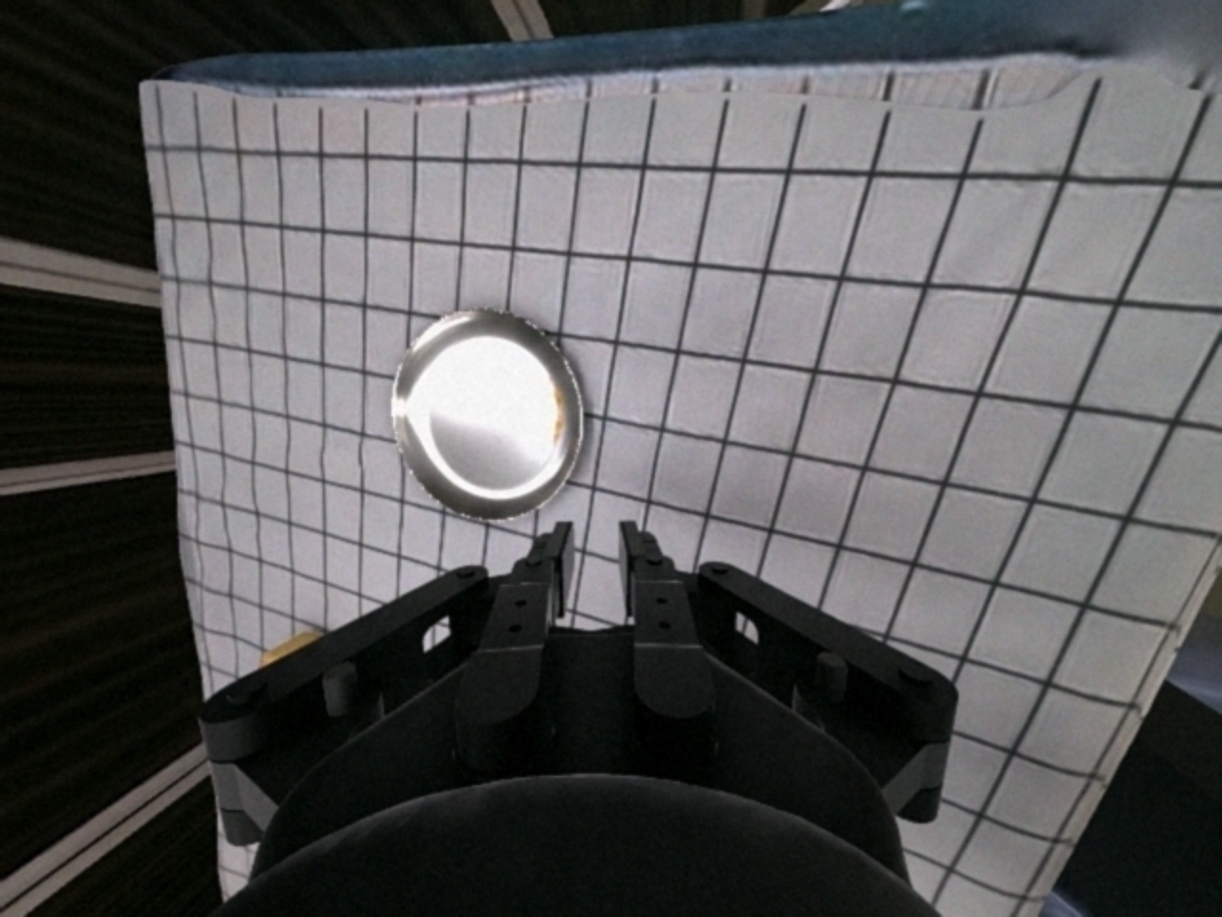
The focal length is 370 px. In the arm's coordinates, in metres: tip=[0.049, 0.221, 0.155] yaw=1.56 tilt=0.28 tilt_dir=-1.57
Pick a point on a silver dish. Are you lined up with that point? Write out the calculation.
Silver dish: pixel (461, 411)
Spot straight below the gripper: (637, 490)
Offset right in the image ≈ -0.127 m
Offset up in the image ≈ 0.050 m
Image right, in the arm's axes = (cos(yaw), sin(yaw)) = (cos(1.56), sin(1.56)) = (0.011, 1.000)
Image up, in the arm's axes = (-sin(yaw), cos(yaw)) = (-1.000, 0.011)
Move = offset right · image right + offset up · image up = -0.127 · (0.011, 1.000) + 0.050 · (-1.000, 0.011) = (-0.051, -0.126) m
Goal = tip + move = (0.049, 0.221) + (-0.051, -0.126) = (-0.002, 0.095) m
Length of the move = √((-0.051)² + (-0.126)²) = 0.136 m
Lined up (within 0.02 m)? 0.136 ≥ 0.02, so no
